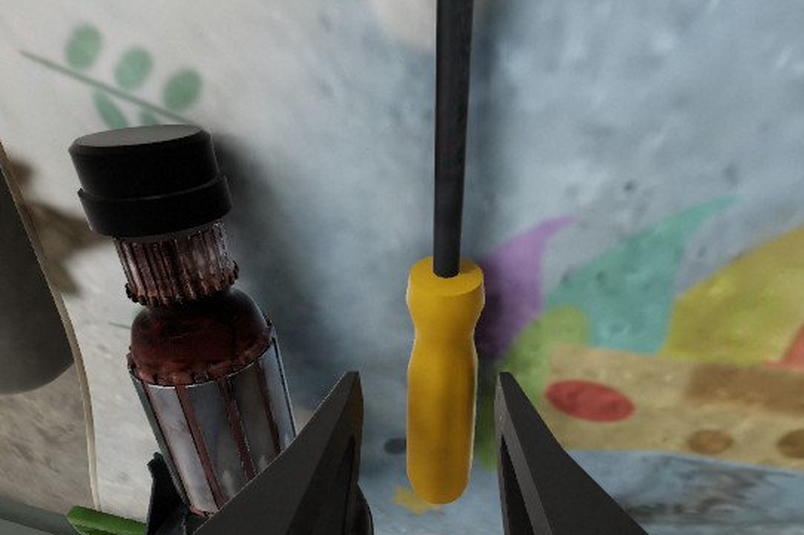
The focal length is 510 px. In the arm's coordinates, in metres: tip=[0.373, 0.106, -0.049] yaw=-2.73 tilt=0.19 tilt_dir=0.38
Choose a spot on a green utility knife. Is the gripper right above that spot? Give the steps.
Green utility knife: pixel (114, 532)
Spot straight below the gripper: (441, 340)
Offset right in the image ≈ -0.176 m
Offset up in the image ≈ -0.168 m
Image right, in the arm's axes = (cos(yaw), sin(yaw)) = (cos(-2.73), sin(-2.73)) = (-0.916, -0.400)
Image up, in the arm's axes = (-sin(yaw), cos(yaw)) = (0.400, -0.916)
Move = offset right * image right + offset up * image up = -0.176 * (-0.916, -0.400) + (-0.168) * (0.400, -0.916) = (0.094, 0.224) m
Goal = tip + move = (0.373, 0.106) + (0.094, 0.224) = (0.467, 0.330) m
Distance to move = sqrt(0.094^2 + 0.224^2) = 0.243 m
Lined up (within 0.02 m)? 0.243 >= 0.02, so no
